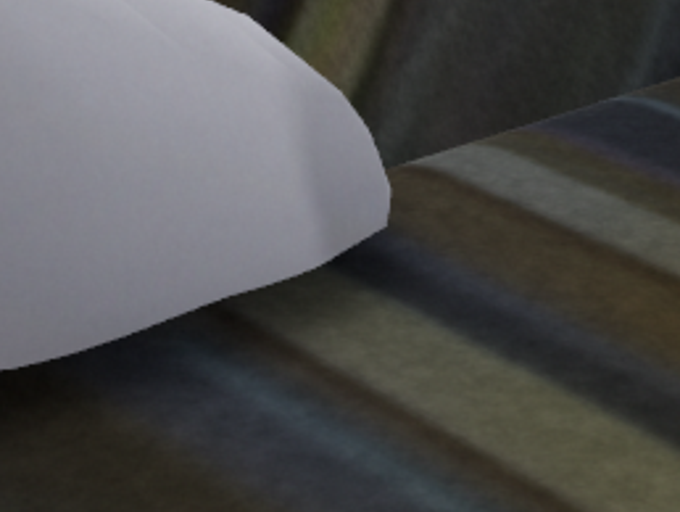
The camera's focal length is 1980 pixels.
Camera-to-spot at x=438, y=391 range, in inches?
12.2 in

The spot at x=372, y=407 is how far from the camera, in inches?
12.0 in

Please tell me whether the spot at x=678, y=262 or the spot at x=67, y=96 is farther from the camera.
The spot at x=678, y=262

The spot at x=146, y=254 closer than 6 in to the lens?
No

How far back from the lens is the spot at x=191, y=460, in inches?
11.4 in

